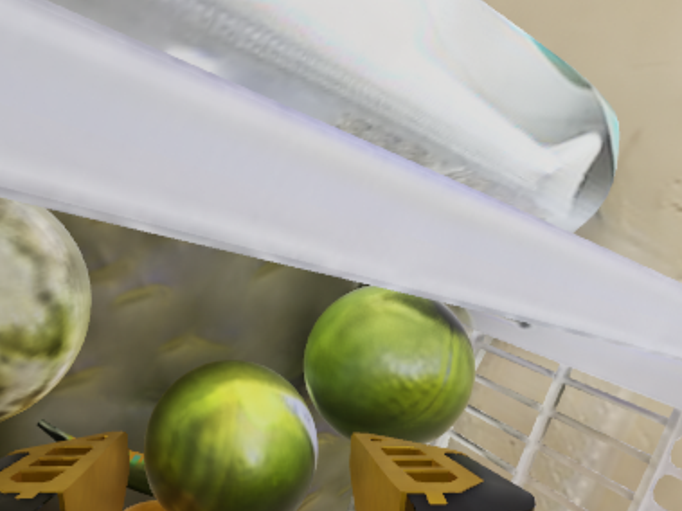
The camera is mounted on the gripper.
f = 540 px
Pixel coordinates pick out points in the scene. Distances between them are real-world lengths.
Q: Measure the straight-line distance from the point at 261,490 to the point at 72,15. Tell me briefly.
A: Approximately 14.6 centimeters.
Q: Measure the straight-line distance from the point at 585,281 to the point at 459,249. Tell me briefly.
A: Approximately 3.0 centimeters.
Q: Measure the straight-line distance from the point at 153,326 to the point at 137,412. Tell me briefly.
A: Approximately 3.3 centimeters.
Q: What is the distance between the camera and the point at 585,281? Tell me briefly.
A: Close to 8.8 centimeters.
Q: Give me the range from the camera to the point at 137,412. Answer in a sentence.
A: I'd estimate 18.2 centimeters.
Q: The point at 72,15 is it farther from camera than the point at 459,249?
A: nope
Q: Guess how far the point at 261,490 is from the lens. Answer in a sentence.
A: The camera is 15.3 centimeters from the point at 261,490.
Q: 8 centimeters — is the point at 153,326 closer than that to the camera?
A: nope
